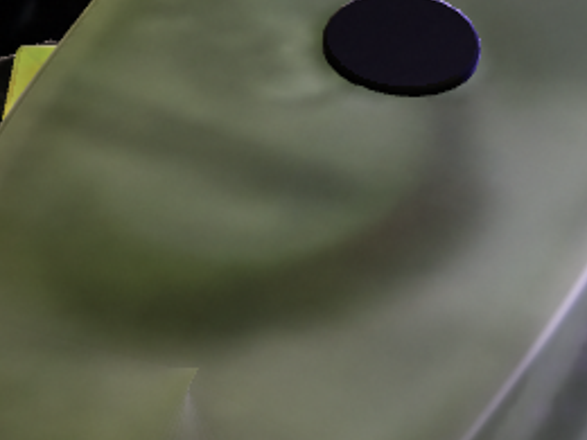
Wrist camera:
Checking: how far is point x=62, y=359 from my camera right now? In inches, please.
I'd say 3.0 in.

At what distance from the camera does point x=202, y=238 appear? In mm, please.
Looks like 83 mm.

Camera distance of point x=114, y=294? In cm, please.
8.0 cm from the camera.

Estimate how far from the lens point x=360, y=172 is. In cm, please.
Maybe 8.8 cm.

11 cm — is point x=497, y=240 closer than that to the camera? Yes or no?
yes

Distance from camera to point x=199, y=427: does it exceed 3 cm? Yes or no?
yes

